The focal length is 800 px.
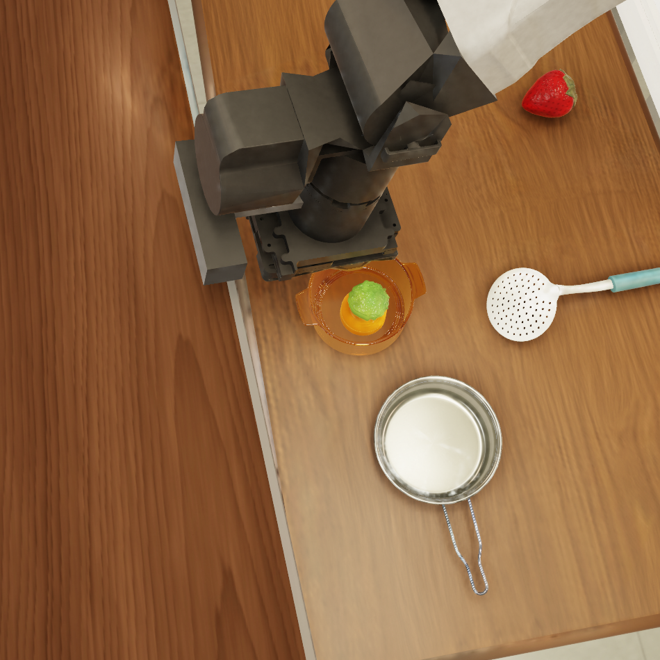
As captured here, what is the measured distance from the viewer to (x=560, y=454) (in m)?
0.629

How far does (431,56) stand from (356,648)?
1.380 ft

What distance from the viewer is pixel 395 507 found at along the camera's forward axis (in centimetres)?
61.5

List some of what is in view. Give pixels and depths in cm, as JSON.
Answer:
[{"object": "red toy strawberry", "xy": [561, 91], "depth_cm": 67.9}, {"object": "silver pan", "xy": [444, 449], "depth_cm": 62.7}, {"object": "orange green toy", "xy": [368, 299], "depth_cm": 61.1}, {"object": "white utensil", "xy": [636, 281], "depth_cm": 65.3}]

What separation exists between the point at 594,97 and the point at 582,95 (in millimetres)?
11

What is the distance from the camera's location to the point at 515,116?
0.715 m

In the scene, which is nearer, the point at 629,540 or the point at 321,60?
the point at 629,540

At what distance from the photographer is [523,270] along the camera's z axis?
0.642 meters

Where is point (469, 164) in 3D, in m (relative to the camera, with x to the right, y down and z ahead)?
(0.124, -0.147, 0.701)

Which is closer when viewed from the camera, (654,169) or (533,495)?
(533,495)

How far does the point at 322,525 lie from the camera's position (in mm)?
611

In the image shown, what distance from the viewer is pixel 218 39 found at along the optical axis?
735 millimetres

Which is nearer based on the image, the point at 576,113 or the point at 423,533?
the point at 423,533

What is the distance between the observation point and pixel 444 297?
0.665 m

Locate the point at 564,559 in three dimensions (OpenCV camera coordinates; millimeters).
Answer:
(176, 172, 606)

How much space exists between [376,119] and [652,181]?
1.342ft

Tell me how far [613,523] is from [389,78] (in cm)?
40.5

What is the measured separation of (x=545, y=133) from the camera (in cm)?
71.1
